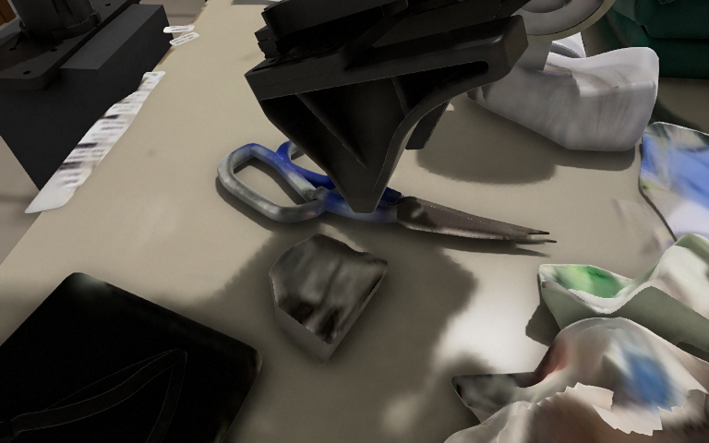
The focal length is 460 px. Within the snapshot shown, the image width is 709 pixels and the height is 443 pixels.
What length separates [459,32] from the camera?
0.136 m

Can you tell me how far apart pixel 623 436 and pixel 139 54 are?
0.490m

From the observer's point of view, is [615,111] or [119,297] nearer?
[119,297]

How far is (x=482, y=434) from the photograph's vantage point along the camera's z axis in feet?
0.495

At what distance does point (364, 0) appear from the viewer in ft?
0.479

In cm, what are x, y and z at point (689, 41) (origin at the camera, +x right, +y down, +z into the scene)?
(24.3, -13.1, 33.7)

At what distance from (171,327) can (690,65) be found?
391 mm

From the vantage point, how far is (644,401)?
14.7 cm

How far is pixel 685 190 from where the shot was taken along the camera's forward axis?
0.262 metres

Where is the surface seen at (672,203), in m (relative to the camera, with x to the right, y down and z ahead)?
(0.178, -0.010, 0.259)

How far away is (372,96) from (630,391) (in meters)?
0.132

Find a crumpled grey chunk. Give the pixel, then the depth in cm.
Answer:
(316, 281), 21.3 cm

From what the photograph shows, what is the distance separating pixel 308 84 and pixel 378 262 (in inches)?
3.67

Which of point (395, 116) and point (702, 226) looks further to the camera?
point (702, 226)

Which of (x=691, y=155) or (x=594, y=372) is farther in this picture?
(x=691, y=155)

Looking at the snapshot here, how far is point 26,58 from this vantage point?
1.323 feet

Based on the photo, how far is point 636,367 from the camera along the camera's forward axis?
15.6cm

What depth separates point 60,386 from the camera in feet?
0.618

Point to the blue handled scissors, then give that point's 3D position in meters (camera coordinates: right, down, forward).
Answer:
(438,216), at (0.045, -0.003, 0.250)
